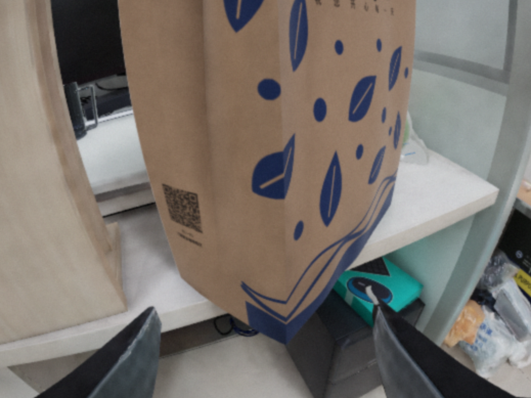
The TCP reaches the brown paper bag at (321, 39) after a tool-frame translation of 2.8 cm right, 9.7 cm up and 7.6 cm forward.
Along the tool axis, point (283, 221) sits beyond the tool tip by 4.1 cm.
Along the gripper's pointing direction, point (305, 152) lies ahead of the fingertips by 6.1 cm.
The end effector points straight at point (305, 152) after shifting 2.0 cm right and 4.3 cm up.
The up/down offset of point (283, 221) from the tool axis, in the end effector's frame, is 1.8 cm up.
